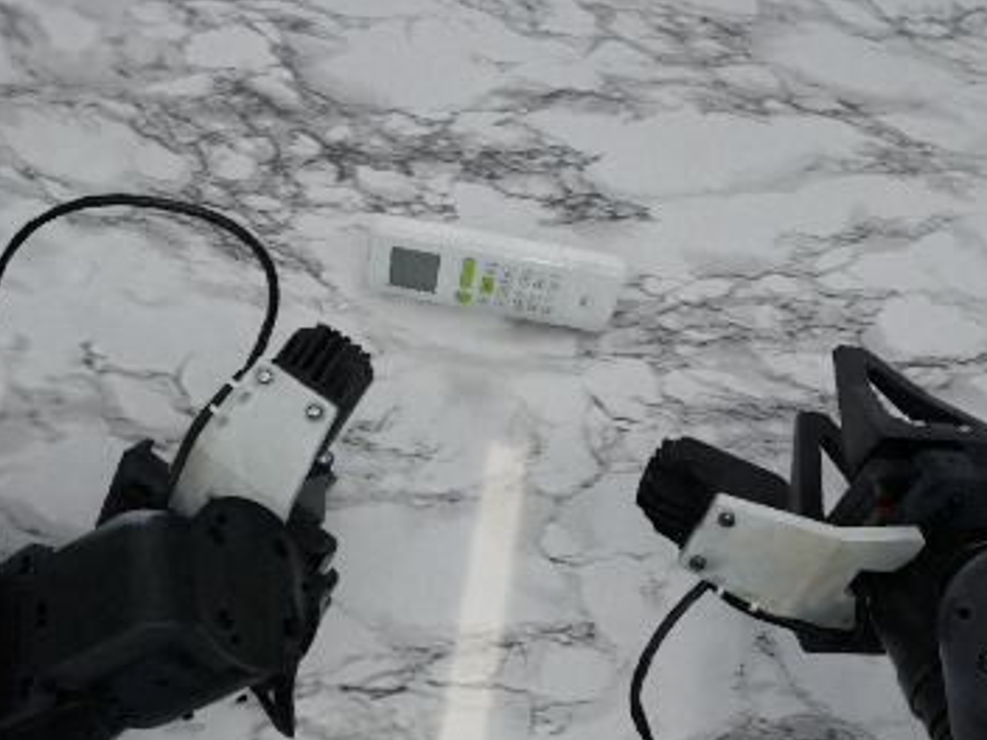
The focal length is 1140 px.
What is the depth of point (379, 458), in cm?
59.2
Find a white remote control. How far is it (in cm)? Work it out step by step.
Position in the image: (424, 259)
Edges: (367, 250), (619, 296)
Size in pixels = sqrt((619 - 367)^2 + (296 - 250)^2) = 256 px
True size: about 13.8 cm
Depth = focal length * true size / size in pixels = 1140 * 13.8 / 256 = 61.5 cm
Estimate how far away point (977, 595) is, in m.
0.31
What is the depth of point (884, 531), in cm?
39.0
